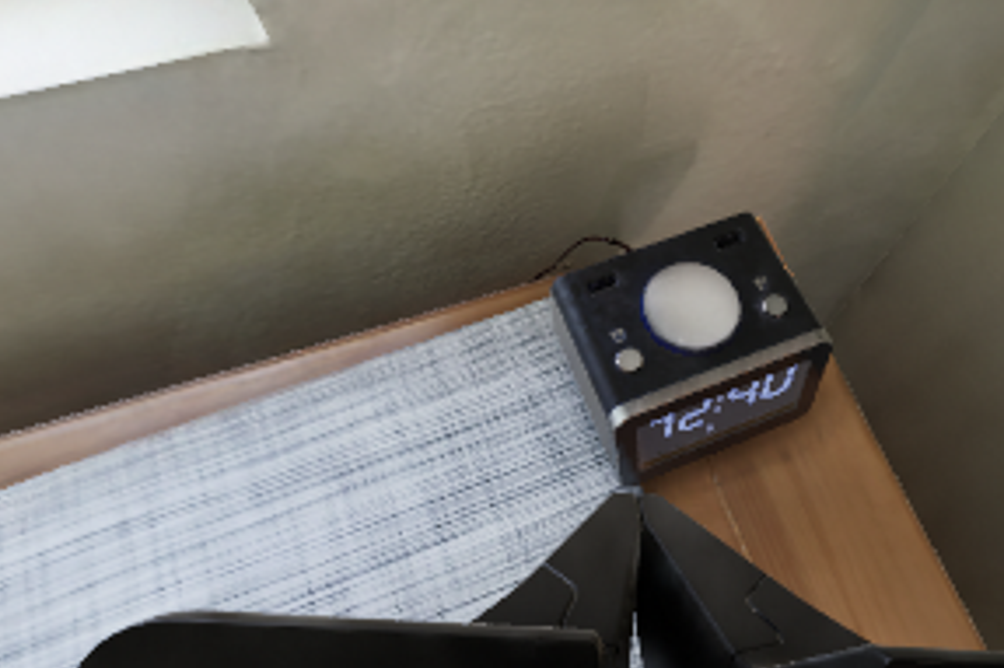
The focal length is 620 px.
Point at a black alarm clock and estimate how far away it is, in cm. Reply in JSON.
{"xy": [683, 375], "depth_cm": 24.3}
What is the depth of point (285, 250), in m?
0.367
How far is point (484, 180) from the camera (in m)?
0.366
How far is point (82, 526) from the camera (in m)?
0.281
